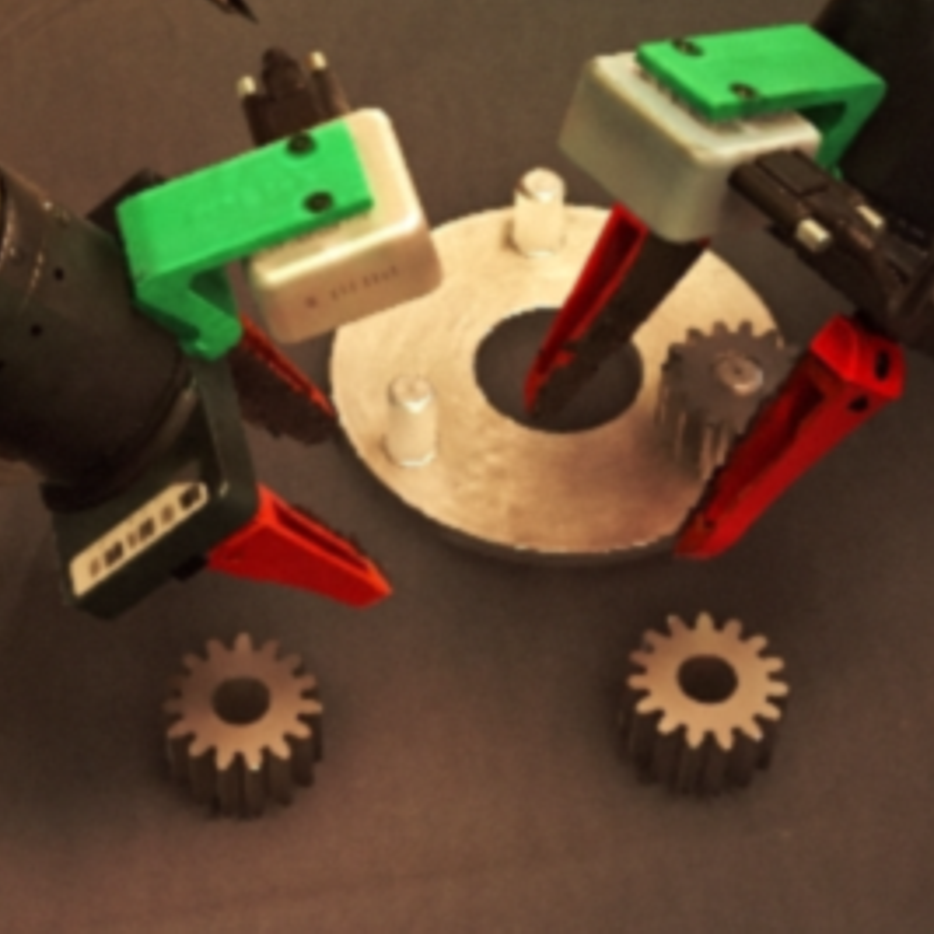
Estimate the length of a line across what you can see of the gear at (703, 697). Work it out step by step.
True size ≈ 4.3 cm
Endpoints: (682, 793), (718, 633)
Apparent size = √((718 − 682)² + (793 − 633)²) = 164 px
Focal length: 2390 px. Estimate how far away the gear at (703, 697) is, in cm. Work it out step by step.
Distance from the camera = focal length × true size ÷ apparent size = 2390 × 4.3 ÷ 164 = 62.7 cm
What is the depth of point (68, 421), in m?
0.54
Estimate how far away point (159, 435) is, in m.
0.54
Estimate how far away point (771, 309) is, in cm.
74.0
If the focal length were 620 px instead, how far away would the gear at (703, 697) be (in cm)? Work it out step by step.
Distance from the camera = focal length × true size ÷ apparent size = 620 × 4.3 ÷ 164 = 16.3 cm
